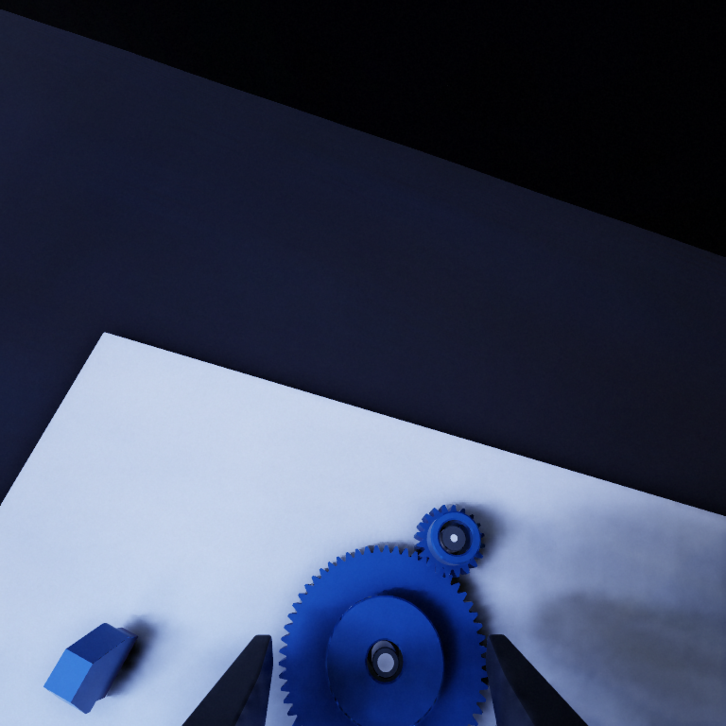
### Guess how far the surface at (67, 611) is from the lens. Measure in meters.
0.161 meters.

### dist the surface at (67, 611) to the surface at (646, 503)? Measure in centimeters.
19.9 centimeters.

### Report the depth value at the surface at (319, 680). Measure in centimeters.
14.5 centimeters.

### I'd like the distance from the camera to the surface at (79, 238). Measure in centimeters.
23.1 centimeters.

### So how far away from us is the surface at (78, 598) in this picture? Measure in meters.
0.163 meters.

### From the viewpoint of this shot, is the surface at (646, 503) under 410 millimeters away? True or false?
True.

